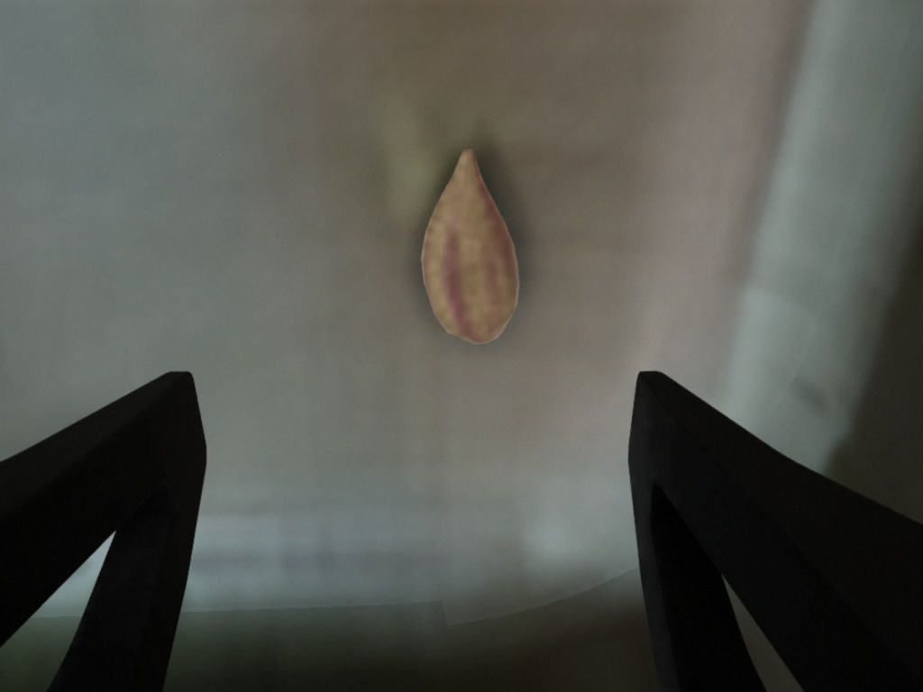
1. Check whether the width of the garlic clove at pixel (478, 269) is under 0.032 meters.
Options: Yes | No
Yes
